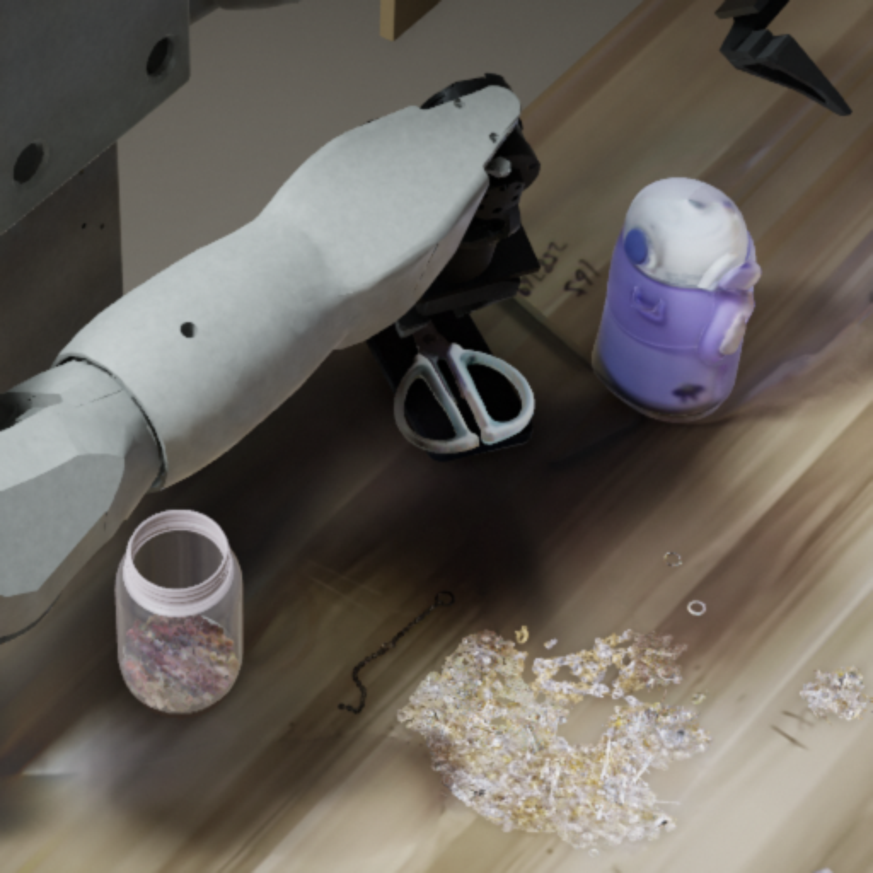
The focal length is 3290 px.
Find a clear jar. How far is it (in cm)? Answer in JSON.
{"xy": [159, 572], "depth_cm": 204.8}
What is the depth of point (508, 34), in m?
3.68
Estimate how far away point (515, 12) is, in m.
3.71
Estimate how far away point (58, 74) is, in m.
1.85
